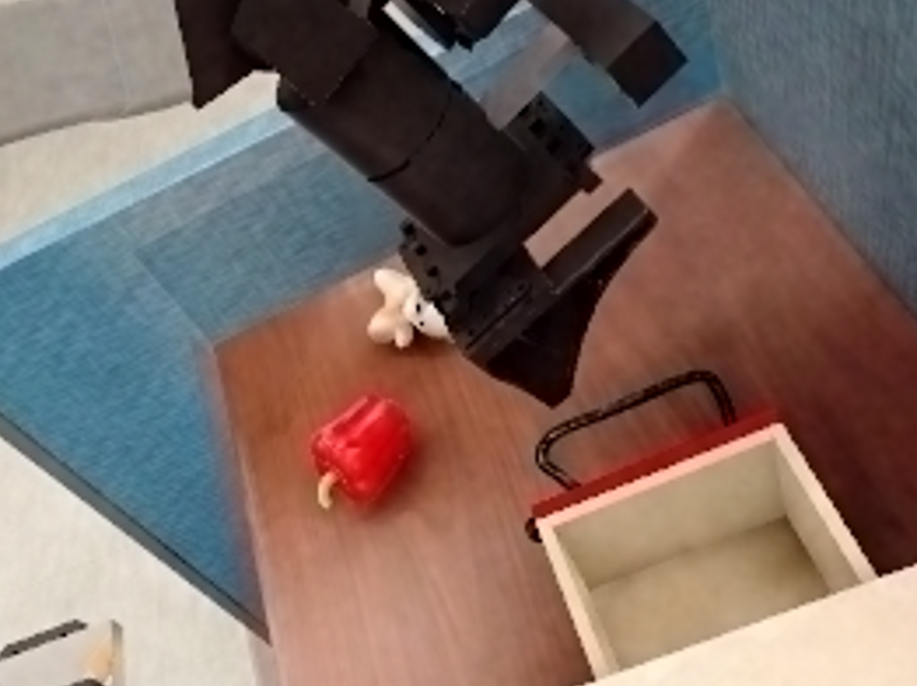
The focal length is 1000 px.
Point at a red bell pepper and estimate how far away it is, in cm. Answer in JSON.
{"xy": [369, 432], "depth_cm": 58.9}
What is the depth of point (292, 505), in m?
0.64
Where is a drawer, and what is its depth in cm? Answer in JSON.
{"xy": [757, 498], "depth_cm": 47.6}
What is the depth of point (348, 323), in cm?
70.7
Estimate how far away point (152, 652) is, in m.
1.56
